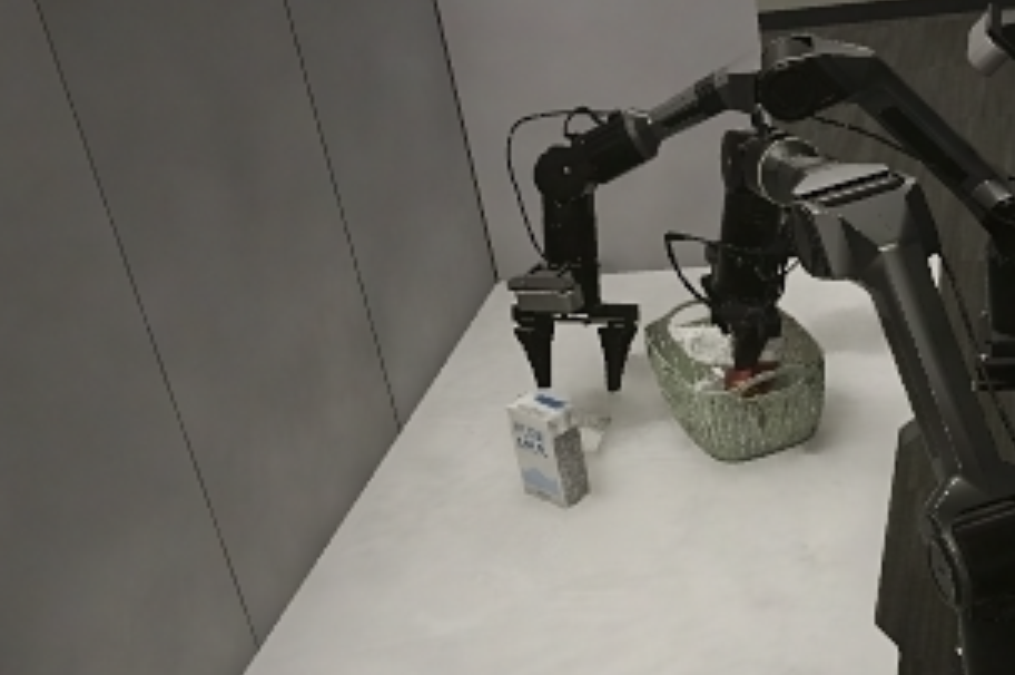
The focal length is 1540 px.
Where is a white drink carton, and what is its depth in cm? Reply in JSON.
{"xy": [552, 436], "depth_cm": 154.1}
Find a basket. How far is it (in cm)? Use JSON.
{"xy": [786, 419], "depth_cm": 158.4}
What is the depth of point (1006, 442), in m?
2.96
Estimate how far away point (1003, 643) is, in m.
1.12
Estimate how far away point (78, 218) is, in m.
1.20
